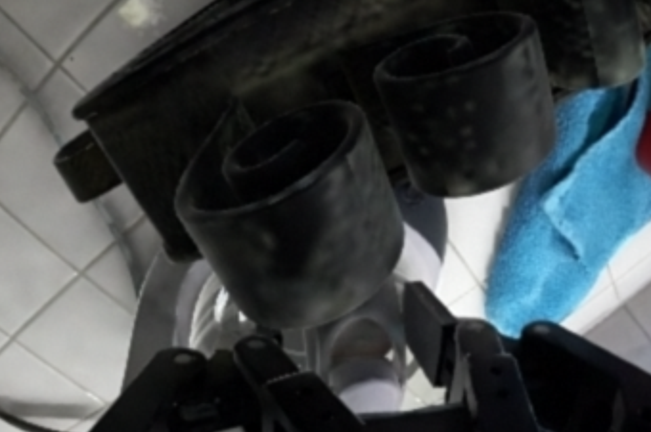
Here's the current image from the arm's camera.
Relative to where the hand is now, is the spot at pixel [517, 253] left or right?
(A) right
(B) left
A
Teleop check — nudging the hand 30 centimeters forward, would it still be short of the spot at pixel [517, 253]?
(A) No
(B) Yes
A
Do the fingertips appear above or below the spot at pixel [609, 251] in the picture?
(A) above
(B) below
B
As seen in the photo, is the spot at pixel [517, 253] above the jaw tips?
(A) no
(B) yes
B
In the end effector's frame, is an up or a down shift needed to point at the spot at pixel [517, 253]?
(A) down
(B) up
A
